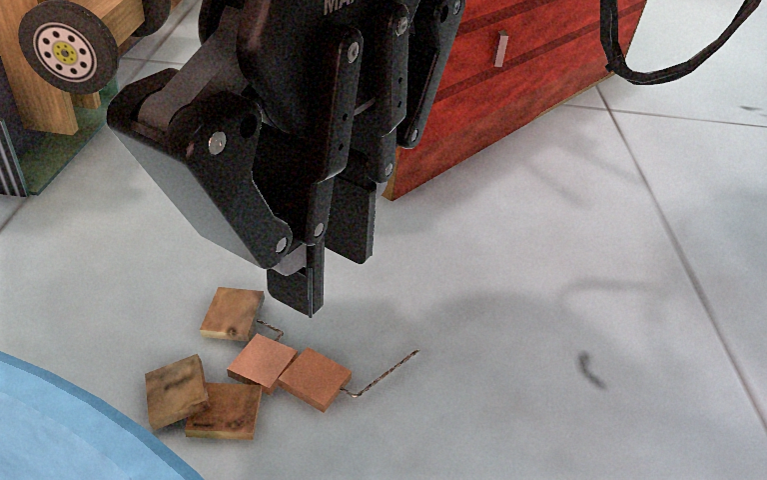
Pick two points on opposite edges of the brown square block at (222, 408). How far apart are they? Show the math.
Real size ~ 2.5 cm
Edges: (221, 438), (224, 383)
Size in the image = sqrt((224 - 221)**2 + (438 - 383)**2) = 55 px
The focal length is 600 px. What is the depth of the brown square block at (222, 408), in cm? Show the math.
Depth = focal length * real size / size in the image = 600 * 2.5 / 55 = 27.3 cm
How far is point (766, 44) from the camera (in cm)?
69.4
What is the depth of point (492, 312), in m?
0.326
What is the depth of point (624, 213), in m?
0.409
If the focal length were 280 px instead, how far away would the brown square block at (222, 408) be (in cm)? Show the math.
Depth = focal length * real size / size in the image = 280 * 2.5 / 55 = 12.7 cm
